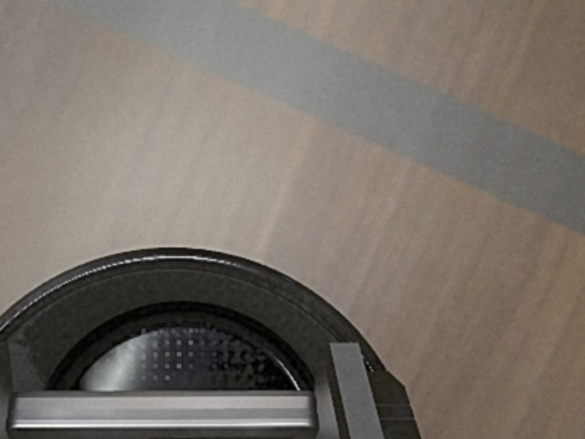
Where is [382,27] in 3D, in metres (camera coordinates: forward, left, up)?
(0.328, -0.025, 0.053)

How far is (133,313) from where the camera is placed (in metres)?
0.304

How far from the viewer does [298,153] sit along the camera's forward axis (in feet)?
1.057

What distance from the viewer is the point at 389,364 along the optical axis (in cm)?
31.7

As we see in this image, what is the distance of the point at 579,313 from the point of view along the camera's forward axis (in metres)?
0.323

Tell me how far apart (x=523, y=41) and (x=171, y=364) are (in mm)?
133

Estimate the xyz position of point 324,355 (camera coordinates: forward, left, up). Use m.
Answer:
(0.193, -0.005, -0.023)

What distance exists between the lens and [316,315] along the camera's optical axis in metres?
0.207

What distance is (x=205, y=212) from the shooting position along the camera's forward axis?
0.318 metres

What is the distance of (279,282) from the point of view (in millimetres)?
207

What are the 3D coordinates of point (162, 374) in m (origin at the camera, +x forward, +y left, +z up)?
(0.306, 0.035, -0.042)

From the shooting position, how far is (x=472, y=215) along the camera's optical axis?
0.324 metres

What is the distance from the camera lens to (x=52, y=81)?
32.0 cm
